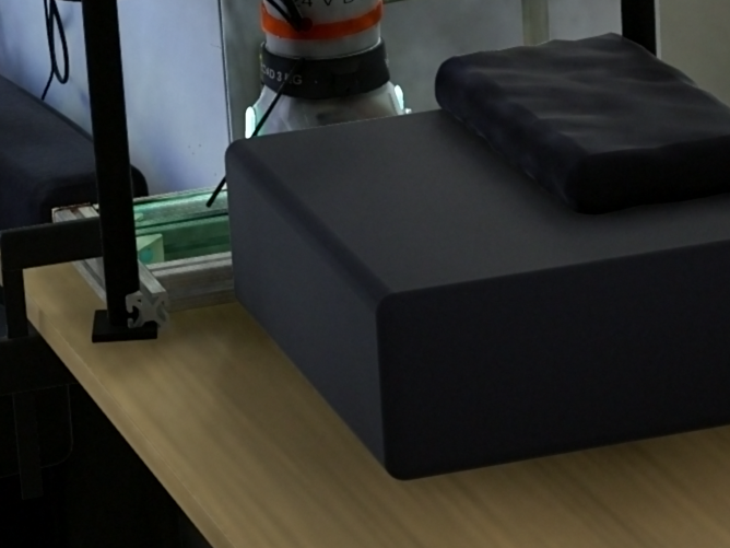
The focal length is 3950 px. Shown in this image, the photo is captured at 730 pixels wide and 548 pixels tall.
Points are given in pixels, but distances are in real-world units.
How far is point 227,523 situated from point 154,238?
0.62 meters

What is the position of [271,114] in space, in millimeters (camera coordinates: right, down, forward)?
(-89, -152, 3752)

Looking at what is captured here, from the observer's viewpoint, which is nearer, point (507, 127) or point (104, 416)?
point (507, 127)

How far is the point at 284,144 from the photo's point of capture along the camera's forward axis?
3571 millimetres

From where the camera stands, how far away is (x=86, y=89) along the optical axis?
4.77m

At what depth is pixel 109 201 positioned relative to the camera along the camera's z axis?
3559 mm

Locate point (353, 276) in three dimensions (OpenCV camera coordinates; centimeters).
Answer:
(-0.9, 0.2, 324.6)

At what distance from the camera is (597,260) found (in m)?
3.23

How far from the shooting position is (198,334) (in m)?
3.59

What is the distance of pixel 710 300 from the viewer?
325.4cm

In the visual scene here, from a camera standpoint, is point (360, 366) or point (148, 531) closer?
point (360, 366)

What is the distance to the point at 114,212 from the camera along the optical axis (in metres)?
3.56

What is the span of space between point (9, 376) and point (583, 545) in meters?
0.79

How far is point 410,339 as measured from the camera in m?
3.18

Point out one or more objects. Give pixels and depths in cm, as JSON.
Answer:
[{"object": "black soft bag", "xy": [635, 116], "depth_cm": 343.3}]

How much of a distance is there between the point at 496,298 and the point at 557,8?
1.40 metres

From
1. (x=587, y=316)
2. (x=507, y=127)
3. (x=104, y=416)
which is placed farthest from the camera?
(x=104, y=416)

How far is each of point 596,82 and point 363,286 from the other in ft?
1.39
